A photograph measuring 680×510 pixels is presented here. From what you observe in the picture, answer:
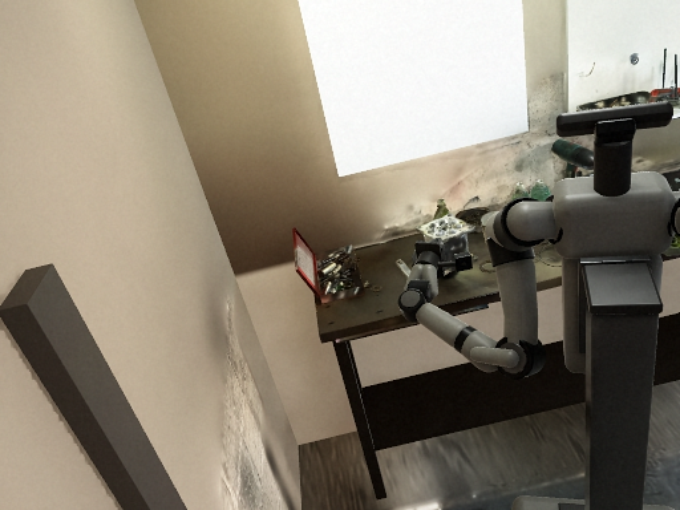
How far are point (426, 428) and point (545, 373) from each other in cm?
49.2

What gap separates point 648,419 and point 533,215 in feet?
1.404

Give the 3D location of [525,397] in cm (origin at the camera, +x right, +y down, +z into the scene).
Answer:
(65.9, 50.8, 208.4)

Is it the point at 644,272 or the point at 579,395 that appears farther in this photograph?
the point at 579,395

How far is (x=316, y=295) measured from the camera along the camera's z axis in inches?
68.16

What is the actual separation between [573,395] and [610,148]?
131.6cm

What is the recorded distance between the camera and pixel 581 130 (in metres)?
0.997

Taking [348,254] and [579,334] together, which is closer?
[579,334]

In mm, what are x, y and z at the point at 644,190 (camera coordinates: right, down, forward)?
(526, -111, 1011)

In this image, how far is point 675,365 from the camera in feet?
6.772

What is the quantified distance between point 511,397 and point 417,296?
94.2 cm

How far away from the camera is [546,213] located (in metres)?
1.074

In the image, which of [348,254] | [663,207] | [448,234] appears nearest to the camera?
[663,207]

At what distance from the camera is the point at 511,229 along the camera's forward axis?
1.088m

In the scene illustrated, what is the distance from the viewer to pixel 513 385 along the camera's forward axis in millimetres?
2143

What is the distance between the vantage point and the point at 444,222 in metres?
1.671

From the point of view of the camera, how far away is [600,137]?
968 mm
